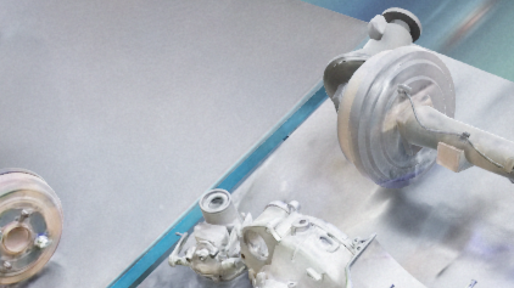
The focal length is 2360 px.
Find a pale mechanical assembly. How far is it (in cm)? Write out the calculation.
Pixel: (211, 235)
Endpoints: (203, 275), (232, 198)
Apparent size = sqrt((232 - 203)^2 + (275 - 198)^2) = 82 px
Physical size ≈ 15.8 cm
Depth = focal length * physical size / apparent size = 2360 * 15.8 / 82 = 454.7 cm
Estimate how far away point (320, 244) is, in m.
4.341
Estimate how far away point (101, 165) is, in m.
4.945
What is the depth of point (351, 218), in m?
4.563
